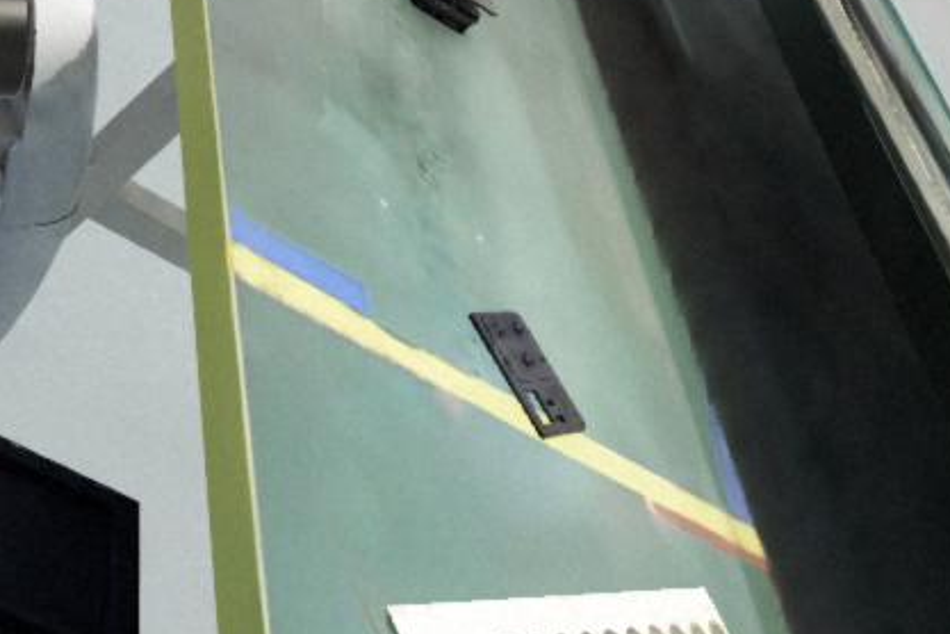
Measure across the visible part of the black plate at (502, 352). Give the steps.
Physical span ≈ 7.4 cm
Edges: (491, 312), (565, 435)
Span in pixels = √((565 − 491)² + (435 − 312)²) = 144 px
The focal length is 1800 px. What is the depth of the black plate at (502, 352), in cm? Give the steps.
Distance from the camera = focal length × physical span / span in pixels = 1800 × 7.4 / 144 = 92.5 cm
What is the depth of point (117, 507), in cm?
92.8
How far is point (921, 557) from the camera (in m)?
1.217
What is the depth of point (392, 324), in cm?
85.0
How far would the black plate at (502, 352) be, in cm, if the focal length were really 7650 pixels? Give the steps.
Distance from the camera = focal length × physical span / span in pixels = 7650 × 7.4 / 144 = 393.1 cm
